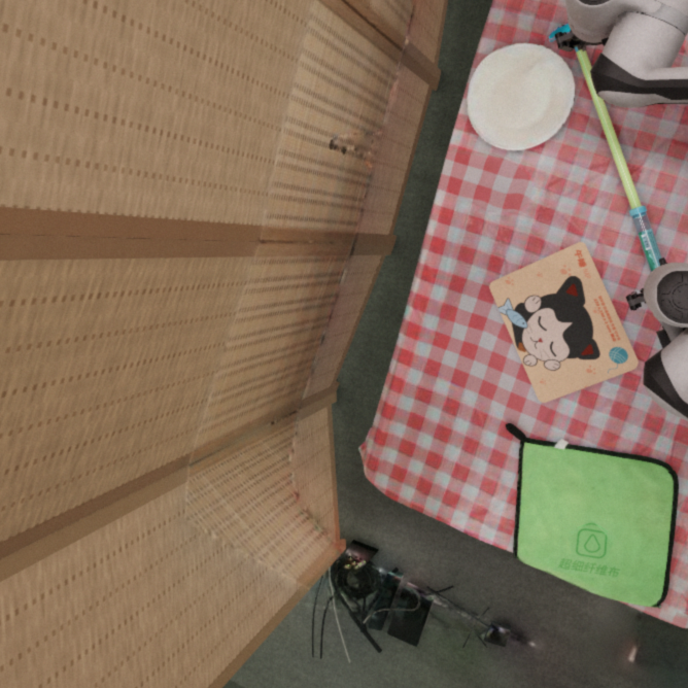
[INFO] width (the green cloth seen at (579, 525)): 0.30m
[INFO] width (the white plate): 0.21m
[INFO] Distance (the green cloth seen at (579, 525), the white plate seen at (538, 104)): 0.82m
